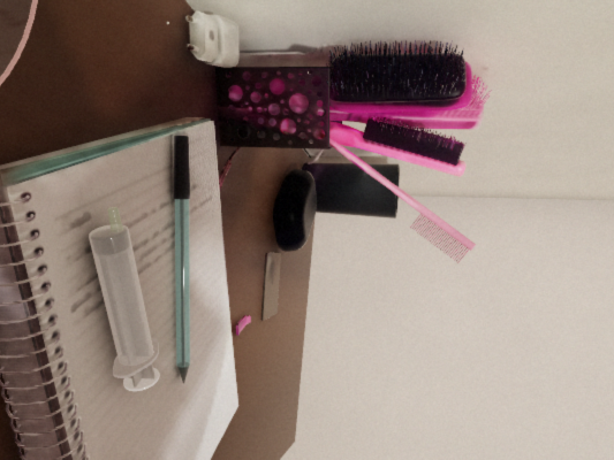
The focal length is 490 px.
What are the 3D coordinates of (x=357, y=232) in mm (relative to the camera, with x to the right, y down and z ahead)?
(114, 6, 1087)

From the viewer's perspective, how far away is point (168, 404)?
1.107 ft

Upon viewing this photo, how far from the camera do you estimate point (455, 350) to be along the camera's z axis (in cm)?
100.8

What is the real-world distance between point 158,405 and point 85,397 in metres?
0.081

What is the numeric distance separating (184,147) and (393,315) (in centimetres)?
81.0

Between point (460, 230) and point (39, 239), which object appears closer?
point (39, 239)

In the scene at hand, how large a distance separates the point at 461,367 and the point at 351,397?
0.239m

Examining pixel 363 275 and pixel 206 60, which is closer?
pixel 206 60

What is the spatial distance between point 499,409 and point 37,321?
968 millimetres

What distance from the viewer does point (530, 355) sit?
97.6 cm

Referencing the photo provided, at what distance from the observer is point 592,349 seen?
95.4 centimetres

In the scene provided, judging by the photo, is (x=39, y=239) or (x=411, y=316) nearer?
(x=39, y=239)

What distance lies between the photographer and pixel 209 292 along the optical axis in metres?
0.392

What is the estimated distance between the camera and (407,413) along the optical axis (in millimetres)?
1010

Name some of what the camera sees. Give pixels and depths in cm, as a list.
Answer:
- thin pink comb [433, 216]: 42.2 cm
- clear plastic syringe [122, 311]: 25.2 cm
- bright pink brush [440, 160]: 42.7 cm
- magenta hairbrush [368, 81]: 40.8 cm
- white plug charger [210, 31]: 37.8 cm
- flat grey-beige slab [270, 304]: 63.0 cm

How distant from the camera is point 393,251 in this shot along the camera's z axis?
1.065 m

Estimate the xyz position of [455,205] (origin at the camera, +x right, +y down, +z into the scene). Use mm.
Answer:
(325, -54, 1051)

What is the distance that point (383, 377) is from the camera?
1030 millimetres
